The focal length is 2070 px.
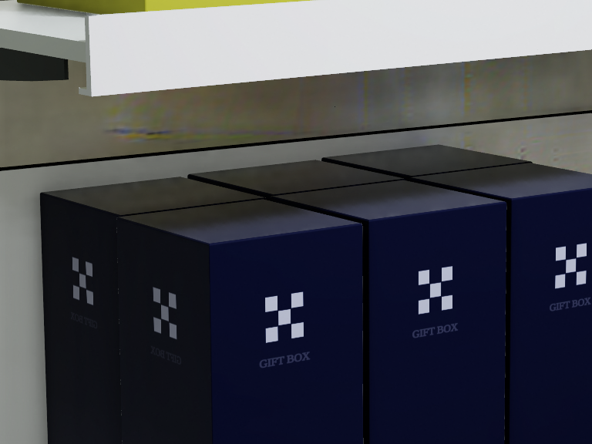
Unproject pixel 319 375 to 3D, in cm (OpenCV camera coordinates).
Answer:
(1.7, 11.1, 149.8)

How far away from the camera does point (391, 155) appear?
1.823 meters

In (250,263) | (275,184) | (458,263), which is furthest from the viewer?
(275,184)

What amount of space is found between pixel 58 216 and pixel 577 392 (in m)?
0.439

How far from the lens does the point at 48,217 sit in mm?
1639

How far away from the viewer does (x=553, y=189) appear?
1638 millimetres

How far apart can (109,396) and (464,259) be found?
291 millimetres

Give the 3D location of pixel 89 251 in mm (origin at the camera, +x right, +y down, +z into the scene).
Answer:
(-159, 23, 1588)

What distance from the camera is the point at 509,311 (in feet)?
5.296

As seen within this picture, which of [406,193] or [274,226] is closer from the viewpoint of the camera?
[274,226]

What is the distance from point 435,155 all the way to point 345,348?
358 millimetres

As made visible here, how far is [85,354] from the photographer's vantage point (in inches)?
63.42

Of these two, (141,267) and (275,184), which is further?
(275,184)

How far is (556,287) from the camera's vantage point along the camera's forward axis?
163.6 centimetres

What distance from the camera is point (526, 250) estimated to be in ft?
5.291

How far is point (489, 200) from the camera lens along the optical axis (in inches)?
62.54

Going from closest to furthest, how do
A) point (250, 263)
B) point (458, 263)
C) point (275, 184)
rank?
point (250, 263)
point (458, 263)
point (275, 184)

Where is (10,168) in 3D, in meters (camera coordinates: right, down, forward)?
(-0.226, -0.042, 1.637)

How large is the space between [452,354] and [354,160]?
27.6 cm

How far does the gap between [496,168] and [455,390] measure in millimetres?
242

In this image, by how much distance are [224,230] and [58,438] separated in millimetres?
291

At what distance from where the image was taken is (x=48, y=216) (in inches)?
64.48

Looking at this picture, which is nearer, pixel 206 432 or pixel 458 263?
pixel 206 432
